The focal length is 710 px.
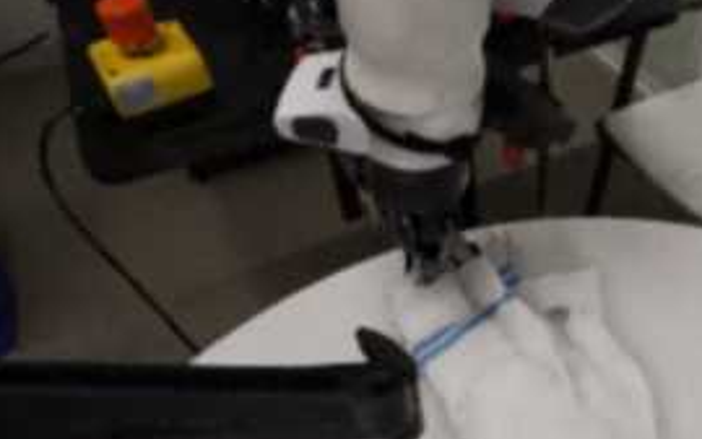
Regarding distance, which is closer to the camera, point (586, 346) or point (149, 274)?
point (586, 346)

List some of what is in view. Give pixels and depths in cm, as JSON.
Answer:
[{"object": "white towel", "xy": [596, 432], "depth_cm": 48.6}, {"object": "emergency stop button", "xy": [131, 11], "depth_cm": 60.8}]

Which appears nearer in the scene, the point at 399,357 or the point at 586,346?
the point at 399,357

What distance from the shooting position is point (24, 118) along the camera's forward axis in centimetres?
225.8

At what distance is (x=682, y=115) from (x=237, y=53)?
0.89m

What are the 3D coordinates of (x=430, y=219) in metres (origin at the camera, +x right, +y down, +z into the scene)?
(0.060, 0.000, 0.520)

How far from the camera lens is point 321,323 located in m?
0.67

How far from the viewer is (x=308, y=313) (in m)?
0.68

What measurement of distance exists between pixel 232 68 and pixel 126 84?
120 mm

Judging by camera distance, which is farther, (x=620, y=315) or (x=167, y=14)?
(x=167, y=14)

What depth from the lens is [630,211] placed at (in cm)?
165.1

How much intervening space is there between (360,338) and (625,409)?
0.27 m

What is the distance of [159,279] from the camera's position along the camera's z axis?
173.1 cm

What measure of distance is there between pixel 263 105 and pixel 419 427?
375 mm

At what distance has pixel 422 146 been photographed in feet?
1.44

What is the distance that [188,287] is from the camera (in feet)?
5.58

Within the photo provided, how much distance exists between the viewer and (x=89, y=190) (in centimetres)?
198.8

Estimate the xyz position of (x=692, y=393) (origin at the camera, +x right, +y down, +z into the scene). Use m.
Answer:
(0.282, 0.146, 0.547)
